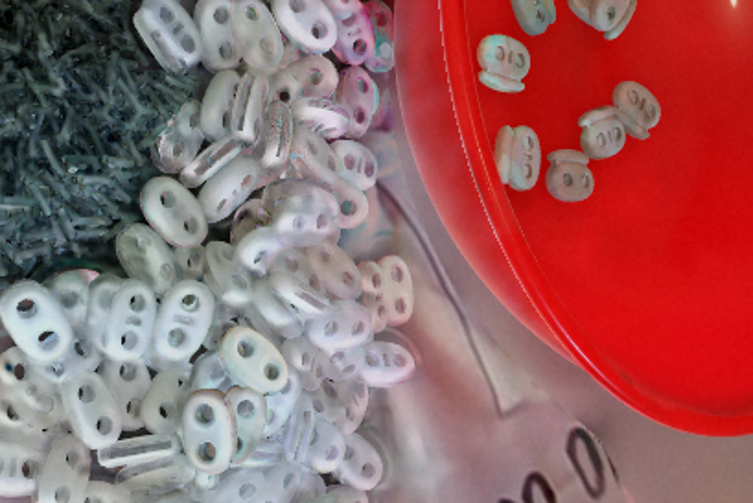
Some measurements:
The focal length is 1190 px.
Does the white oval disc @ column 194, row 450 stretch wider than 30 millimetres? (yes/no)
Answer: No.
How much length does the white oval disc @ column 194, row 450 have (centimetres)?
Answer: Best guess, 2.3 centimetres.
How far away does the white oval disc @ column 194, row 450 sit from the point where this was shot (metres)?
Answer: Depth: 0.320 metres.
